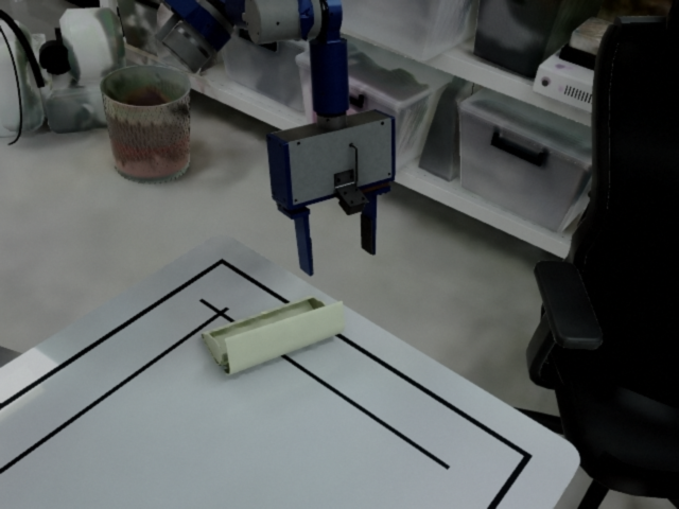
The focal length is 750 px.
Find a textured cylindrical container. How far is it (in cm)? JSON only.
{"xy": [132, 112], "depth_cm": 234.5}
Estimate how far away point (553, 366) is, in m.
1.542
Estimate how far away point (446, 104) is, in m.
2.225
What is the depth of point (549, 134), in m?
2.085
